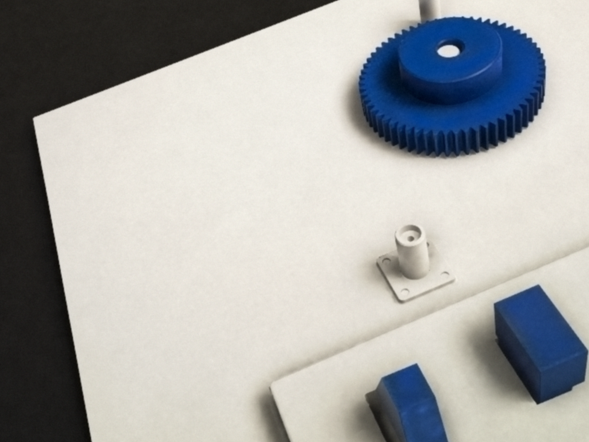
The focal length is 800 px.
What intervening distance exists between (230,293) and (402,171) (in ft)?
0.222

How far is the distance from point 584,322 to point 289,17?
0.634 ft

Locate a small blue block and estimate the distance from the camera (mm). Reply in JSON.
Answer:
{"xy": [399, 401], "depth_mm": 175}

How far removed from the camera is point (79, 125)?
30.7 centimetres

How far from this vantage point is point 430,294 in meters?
0.223

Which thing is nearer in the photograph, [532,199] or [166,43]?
[532,199]

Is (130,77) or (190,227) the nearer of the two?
(190,227)

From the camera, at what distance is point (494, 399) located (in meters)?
0.189

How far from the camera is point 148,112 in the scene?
0.304 meters

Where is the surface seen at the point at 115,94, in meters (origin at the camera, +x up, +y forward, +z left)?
(0.050, 0.316, 0.071)

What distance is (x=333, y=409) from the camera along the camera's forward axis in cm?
19.6

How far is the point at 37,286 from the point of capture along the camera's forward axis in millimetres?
266

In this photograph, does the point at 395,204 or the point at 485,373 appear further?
the point at 395,204

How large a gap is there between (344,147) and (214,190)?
0.152 ft

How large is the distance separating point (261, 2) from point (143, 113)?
8.3 cm

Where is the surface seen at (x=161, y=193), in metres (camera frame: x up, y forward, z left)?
(0.009, 0.273, 0.045)

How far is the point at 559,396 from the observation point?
186mm

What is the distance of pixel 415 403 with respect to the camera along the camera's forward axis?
0.174 metres
